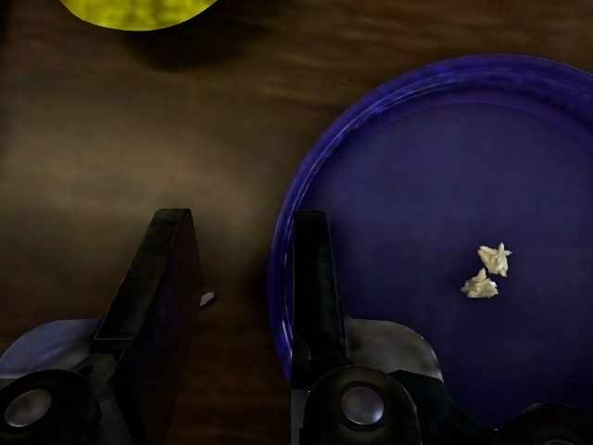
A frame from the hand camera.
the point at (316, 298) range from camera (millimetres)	61
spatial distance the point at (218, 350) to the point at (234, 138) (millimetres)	51
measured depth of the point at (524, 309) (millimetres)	102
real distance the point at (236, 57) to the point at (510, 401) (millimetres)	104
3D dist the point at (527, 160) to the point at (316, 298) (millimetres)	71
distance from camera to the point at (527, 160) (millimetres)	103
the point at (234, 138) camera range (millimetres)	105
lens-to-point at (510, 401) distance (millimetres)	101
